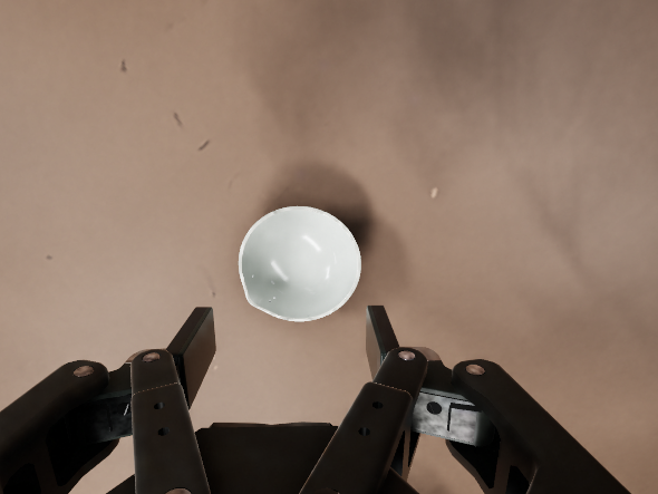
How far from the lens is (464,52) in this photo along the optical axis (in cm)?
20.5

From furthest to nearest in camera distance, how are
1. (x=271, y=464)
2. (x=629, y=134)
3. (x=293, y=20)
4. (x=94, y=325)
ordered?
(x=94, y=325)
(x=629, y=134)
(x=293, y=20)
(x=271, y=464)

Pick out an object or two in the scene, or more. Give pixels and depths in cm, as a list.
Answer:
- white bowl [296,273]: 23.1 cm

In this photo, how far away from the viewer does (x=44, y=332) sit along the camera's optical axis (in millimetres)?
242

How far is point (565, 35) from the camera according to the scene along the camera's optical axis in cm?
20.5

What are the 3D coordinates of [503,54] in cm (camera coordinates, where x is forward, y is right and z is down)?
(20.6, 9.1, -10.1)

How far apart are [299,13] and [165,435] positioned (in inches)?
7.84

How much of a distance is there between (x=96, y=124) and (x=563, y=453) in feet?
0.803

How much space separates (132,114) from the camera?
0.679 feet

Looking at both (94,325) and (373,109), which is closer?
(373,109)

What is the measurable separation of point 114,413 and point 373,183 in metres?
0.168

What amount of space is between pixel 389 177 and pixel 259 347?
0.136 m

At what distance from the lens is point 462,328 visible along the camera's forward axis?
0.251 metres

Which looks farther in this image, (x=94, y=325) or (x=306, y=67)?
(x=94, y=325)

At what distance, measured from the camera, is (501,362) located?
259 mm

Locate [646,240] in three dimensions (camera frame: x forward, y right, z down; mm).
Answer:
(238, 188, -4)

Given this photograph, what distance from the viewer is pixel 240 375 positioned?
0.255m

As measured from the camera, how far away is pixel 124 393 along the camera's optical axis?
0.349 ft
